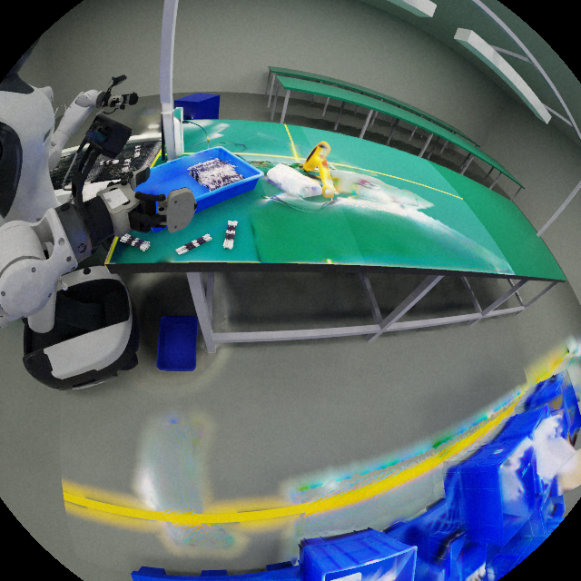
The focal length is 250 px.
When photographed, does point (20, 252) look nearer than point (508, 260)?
Yes

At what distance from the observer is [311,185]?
84.1cm

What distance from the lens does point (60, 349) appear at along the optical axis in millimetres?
755

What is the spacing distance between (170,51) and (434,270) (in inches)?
50.21

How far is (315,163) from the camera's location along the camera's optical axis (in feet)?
2.95

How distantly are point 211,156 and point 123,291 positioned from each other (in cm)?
83.1

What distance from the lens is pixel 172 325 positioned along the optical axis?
1.33m

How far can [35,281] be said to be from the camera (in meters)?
0.15

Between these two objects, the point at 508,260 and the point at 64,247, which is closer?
the point at 64,247

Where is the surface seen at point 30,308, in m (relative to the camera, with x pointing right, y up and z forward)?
(-0.273, -0.019, 0.153)

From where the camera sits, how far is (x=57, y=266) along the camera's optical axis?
17.7 centimetres

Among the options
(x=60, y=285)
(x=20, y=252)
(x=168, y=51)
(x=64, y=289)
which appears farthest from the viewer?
(x=60, y=285)

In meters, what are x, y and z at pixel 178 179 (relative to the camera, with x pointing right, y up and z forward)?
(-0.425, 0.422, 0.801)

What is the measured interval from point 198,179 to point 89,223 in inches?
27.32

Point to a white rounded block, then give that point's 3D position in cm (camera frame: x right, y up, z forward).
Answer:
(300, 189), at (3.4, 36.0, 82.4)

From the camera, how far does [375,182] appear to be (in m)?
1.04

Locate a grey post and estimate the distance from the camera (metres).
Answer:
(170, 132), 0.765 metres

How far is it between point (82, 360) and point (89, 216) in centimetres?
99.6

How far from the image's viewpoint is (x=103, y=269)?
1.06 metres
